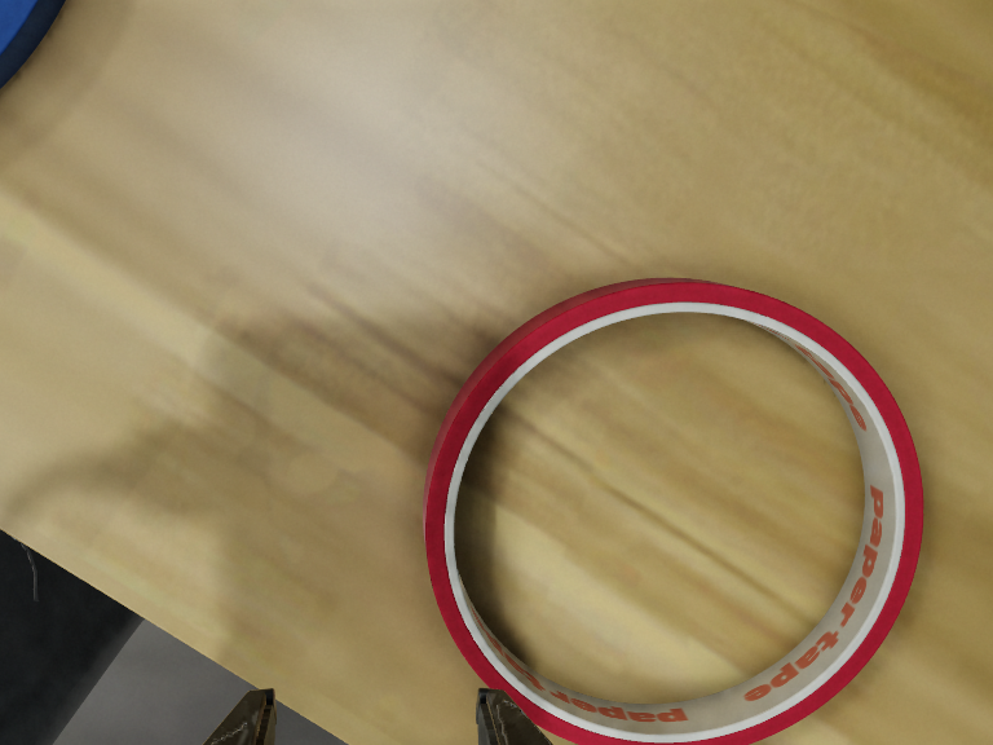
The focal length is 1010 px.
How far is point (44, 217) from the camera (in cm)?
17.7
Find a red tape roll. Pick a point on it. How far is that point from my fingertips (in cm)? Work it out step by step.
Where the fingertips would meet: pixel (377, 695), depth ≈ 13.7 cm
Red tape roll: pixel (873, 617), depth ≈ 17.6 cm
Ahead = object depth - fingertip depth = 17.6 - 13.7 = 3.9 cm
Right of the fingertips ≈ 8.7 cm
Down from the fingertips ≈ -0.1 cm
Straight-line distance = √(ahead² + right² + down²) = √(3.9² + 8.7² + (-0.1)²) = 9.5 cm
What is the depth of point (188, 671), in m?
0.834
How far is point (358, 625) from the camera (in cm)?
19.0
